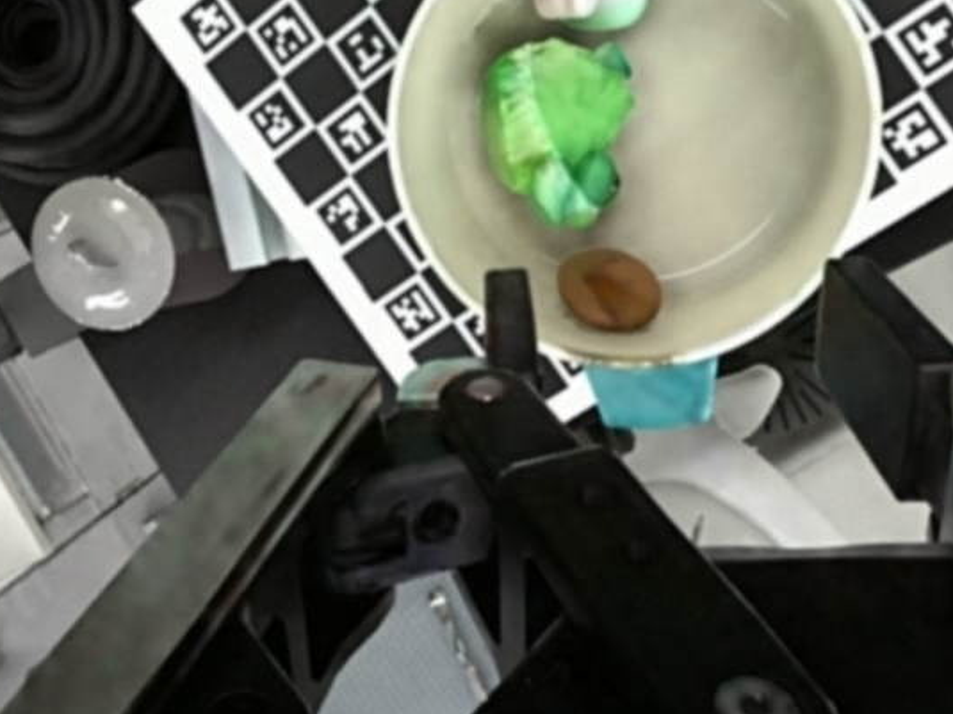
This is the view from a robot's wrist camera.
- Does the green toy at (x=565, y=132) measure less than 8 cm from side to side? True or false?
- true
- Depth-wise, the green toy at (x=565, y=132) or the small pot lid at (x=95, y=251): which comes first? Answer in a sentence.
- Between the green toy at (x=565, y=132) and the small pot lid at (x=95, y=251), the lens is nearest to the green toy.
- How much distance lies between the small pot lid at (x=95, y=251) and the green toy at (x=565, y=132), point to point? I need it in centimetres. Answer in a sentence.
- The small pot lid at (x=95, y=251) and the green toy at (x=565, y=132) are 17.6 cm apart.
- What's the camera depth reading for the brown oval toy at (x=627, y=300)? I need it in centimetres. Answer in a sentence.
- The brown oval toy at (x=627, y=300) has a depth from the camera of 29.1 cm.
